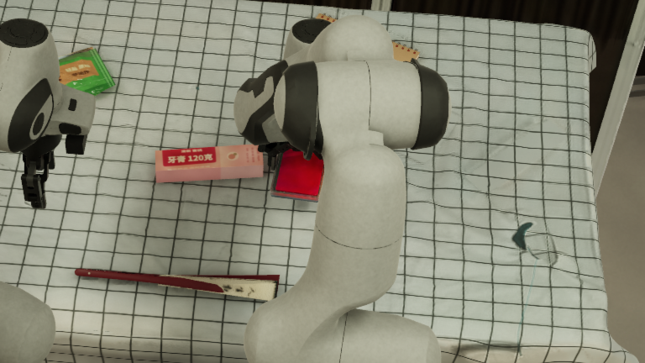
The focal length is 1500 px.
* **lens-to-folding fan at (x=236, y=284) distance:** 2.40 metres.
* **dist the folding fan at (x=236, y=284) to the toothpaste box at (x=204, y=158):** 0.26 metres.
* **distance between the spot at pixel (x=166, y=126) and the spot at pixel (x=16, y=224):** 0.33 metres.
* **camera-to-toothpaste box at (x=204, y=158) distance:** 2.55 metres.
